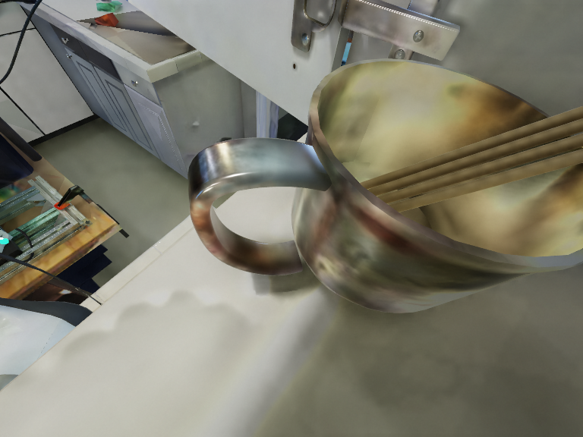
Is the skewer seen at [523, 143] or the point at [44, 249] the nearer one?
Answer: the skewer seen at [523, 143]
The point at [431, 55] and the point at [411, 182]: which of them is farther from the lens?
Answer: the point at [431, 55]
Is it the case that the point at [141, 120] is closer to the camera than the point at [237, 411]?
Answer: nope
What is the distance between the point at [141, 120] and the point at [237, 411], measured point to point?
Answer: 187.5 cm
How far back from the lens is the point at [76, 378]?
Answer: 9.0 cm
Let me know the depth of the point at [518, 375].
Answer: 10.8 cm
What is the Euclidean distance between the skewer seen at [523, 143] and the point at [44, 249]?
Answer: 102.1 cm
